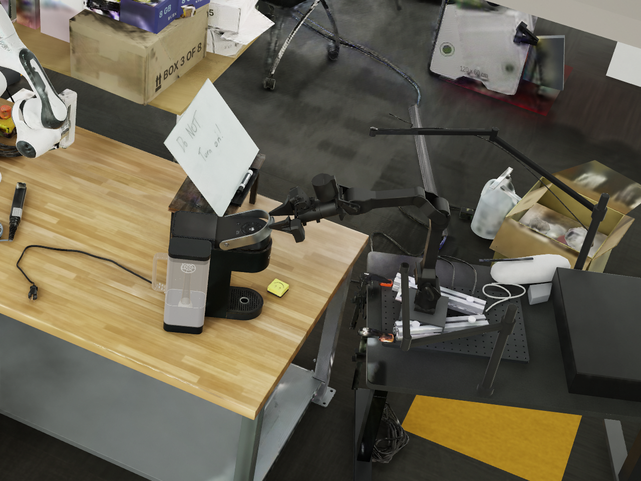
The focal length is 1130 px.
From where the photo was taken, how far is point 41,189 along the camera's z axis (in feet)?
12.508

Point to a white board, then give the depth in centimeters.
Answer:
[228, 146], 365.2 centimeters

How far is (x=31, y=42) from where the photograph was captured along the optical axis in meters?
4.449

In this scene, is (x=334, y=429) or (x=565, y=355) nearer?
(x=565, y=355)

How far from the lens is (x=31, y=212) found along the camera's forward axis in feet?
12.182

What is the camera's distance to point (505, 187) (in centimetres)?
495.4

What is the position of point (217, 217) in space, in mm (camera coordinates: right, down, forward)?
(-304, -67, 3335)

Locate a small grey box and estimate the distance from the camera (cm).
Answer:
[536,296], 367.2 cm

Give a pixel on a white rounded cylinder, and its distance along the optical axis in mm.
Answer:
(501, 273), 3698 mm

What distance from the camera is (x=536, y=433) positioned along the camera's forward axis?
14.015ft

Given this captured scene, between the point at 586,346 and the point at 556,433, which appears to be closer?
the point at 586,346

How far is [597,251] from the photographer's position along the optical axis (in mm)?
4631

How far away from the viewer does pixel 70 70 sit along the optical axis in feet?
14.229

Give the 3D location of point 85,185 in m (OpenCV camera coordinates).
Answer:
(-0.798, -0.188, 3.861)

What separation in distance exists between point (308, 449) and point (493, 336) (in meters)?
0.908

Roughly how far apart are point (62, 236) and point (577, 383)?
1.674 m

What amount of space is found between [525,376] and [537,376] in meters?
0.040

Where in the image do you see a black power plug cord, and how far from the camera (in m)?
[32,295], 3.389 m

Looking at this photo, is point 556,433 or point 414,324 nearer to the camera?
point 414,324

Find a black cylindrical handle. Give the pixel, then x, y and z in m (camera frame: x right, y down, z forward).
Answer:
[20, 190], at (-0.989, -0.166, 3.744)

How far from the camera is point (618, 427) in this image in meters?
4.263

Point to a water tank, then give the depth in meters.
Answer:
(192, 297), 3.292 meters

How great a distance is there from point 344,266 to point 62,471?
3.894 feet
